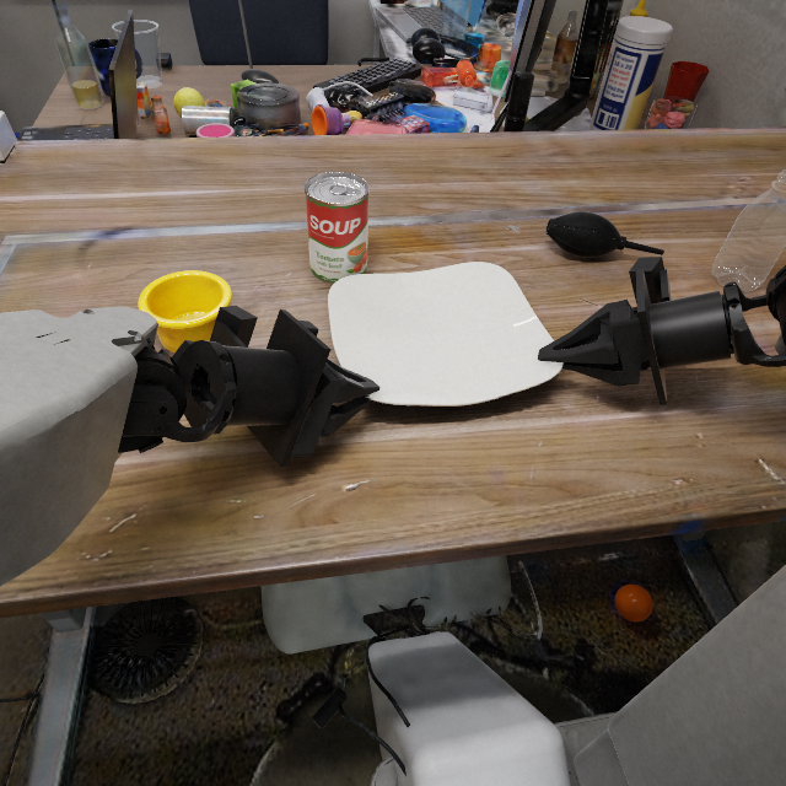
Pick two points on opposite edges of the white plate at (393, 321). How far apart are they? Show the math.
Physical size ~ 21.2 cm
Opposite edges: (334, 348), (542, 325)
Apparent size = sqrt((542 - 334)**2 + (348 - 325)**2) = 209 px
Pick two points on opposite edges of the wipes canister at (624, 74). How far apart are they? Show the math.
Physical size ~ 10.4 cm
Opposite edges: (605, 69), (653, 82)
Apparent size = sqrt((653 - 605)**2 + (82 - 69)**2) = 50 px
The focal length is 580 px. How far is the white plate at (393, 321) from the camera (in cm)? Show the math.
Depth = focal length * physical size / apparent size = 580 * 21.2 / 209 = 58.8 cm
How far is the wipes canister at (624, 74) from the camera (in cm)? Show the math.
Depth = focal length * physical size / apparent size = 580 * 10.4 / 50 = 120.6 cm
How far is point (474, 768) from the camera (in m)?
0.700
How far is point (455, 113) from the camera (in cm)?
131.3
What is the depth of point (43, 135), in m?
1.162
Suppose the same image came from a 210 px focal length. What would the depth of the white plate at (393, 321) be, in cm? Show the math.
Depth = focal length * physical size / apparent size = 210 * 21.2 / 209 = 21.3 cm
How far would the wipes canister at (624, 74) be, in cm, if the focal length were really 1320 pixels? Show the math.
Depth = focal length * physical size / apparent size = 1320 * 10.4 / 50 = 274.6 cm
